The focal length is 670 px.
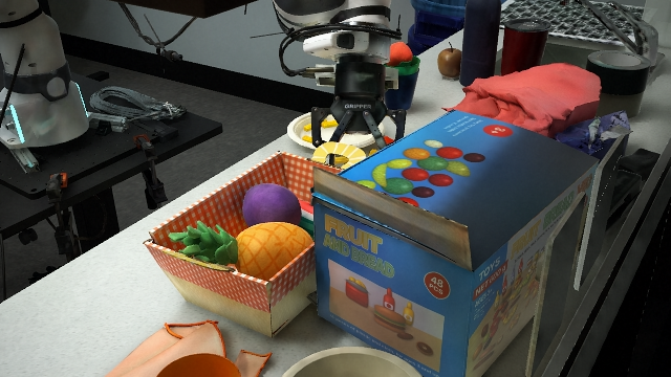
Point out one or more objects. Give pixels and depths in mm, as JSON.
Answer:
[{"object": "brown toy apple", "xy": [447, 68], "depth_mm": 1475}]

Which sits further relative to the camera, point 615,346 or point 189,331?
point 615,346

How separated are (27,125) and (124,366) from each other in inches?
29.36

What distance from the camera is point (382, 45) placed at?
0.976 metres

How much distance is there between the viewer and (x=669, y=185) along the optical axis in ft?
3.150

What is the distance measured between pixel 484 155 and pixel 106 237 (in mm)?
929

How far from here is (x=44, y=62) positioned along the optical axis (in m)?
1.259

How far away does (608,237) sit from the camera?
94.0 cm

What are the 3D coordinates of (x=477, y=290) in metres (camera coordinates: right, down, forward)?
(0.133, 0.096, 0.631)

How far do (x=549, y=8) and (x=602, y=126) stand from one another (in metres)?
0.904

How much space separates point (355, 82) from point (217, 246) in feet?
1.117

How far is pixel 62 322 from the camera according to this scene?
0.807 m

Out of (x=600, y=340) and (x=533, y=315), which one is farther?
(x=533, y=315)

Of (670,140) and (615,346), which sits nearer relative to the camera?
(670,140)

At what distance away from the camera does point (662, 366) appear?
6.273 feet

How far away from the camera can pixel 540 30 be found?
1.318 metres

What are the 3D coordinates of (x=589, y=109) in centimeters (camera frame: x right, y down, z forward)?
(43.6, -13.6, 115.7)

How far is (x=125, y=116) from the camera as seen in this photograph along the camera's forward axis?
4.886 ft
